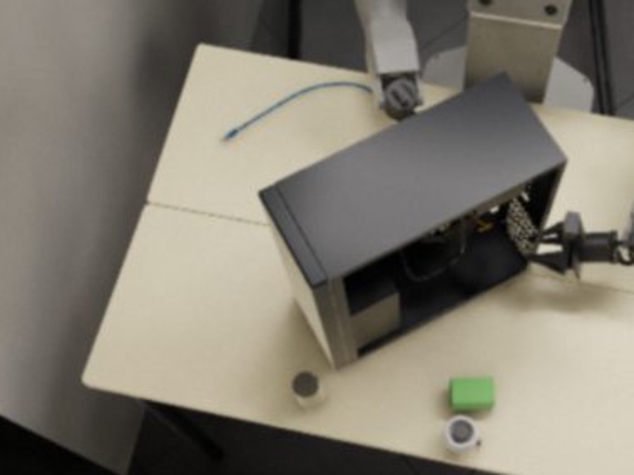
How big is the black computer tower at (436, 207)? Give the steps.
True size: about 47.3 cm
Edge pixels: (291, 284), (558, 144)
Apparent size = sqrt((558 - 291)^2 + (284 - 144)^2) = 301 px
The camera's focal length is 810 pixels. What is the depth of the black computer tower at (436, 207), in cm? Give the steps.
Depth = focal length * true size / apparent size = 810 * 47.3 / 301 = 127.3 cm
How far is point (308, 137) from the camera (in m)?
1.753
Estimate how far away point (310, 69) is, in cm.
181.3
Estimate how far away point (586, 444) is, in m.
1.511
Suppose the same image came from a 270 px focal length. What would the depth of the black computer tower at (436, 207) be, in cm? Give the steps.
Depth = focal length * true size / apparent size = 270 * 47.3 / 301 = 42.4 cm
